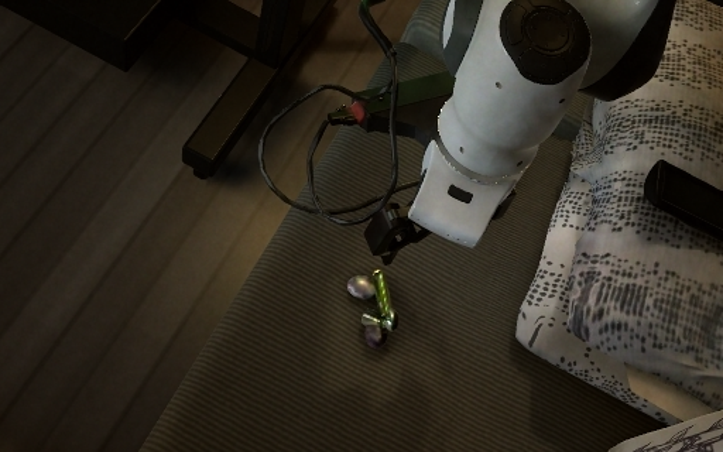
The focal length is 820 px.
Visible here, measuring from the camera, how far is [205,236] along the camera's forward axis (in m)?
1.519

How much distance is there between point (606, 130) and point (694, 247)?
198 millimetres

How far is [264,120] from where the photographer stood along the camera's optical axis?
1661mm

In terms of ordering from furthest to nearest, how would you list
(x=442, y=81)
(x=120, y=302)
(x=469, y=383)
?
(x=120, y=302), (x=469, y=383), (x=442, y=81)

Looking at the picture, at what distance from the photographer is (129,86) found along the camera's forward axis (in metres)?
1.630

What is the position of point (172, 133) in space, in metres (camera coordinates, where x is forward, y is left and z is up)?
(1.603, 0.367, 0.180)

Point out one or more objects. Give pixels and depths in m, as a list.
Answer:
- black remote control [661, 191]: 0.915 m
- shiny toy [373, 318]: 0.966 m

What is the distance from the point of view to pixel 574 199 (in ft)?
3.496

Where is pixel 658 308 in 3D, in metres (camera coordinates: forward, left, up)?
(0.905, -0.326, -0.091)

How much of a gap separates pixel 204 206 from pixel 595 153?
0.764 meters

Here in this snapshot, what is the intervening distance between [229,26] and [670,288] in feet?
3.301

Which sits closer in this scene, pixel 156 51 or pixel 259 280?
pixel 259 280

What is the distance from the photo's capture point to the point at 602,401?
1.019m

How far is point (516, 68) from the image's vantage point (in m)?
0.578

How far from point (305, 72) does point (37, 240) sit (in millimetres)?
640

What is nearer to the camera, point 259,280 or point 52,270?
point 259,280

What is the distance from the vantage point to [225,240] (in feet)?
4.999

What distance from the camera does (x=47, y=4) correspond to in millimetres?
1423
